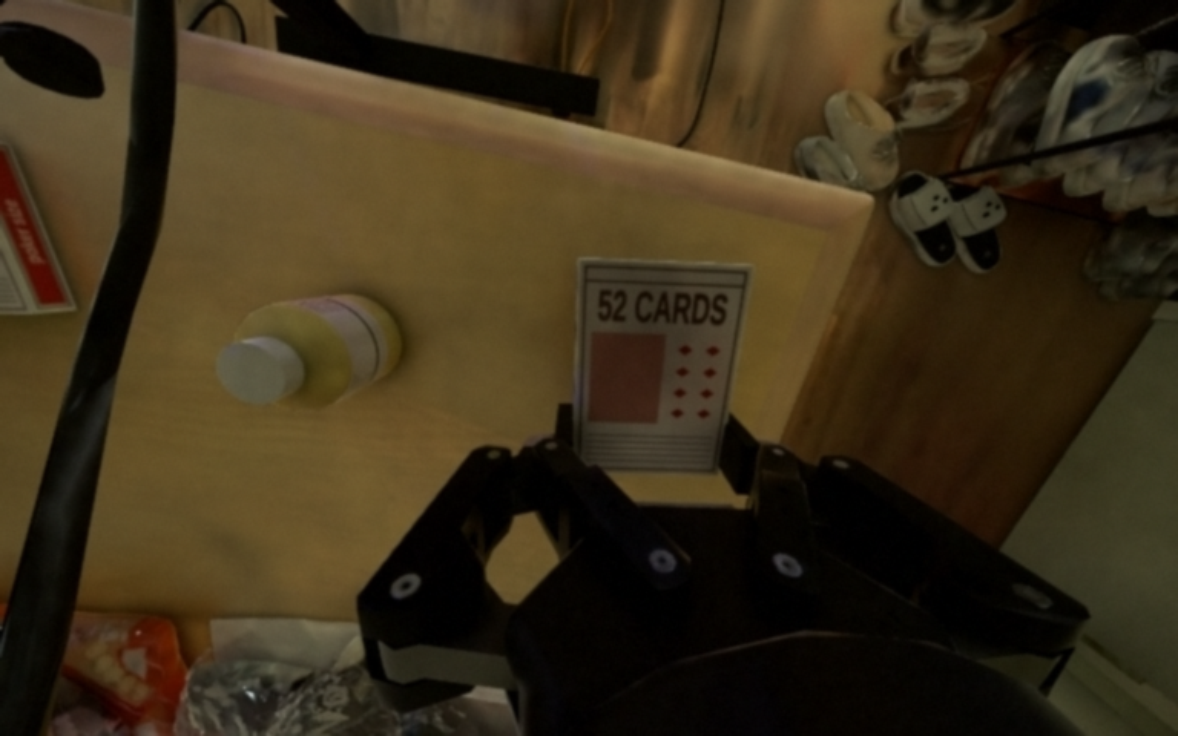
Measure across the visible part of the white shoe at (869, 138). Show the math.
True span ≈ 24.4 cm
Edge pixels: (839, 92), (895, 176)
Span in the image = √((895 - 839)² + (176 - 92)²) = 101 px
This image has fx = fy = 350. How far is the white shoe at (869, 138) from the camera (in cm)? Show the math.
Distance from the camera = focal length · true span / span in the image = 350 · 24.4 / 101 = 84.6 cm
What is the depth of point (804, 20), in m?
0.80
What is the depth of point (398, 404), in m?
0.23
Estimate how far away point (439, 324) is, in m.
0.22
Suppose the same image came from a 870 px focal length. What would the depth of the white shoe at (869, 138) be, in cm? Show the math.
Distance from the camera = focal length · true span / span in the image = 870 · 24.4 / 101 = 210.2 cm
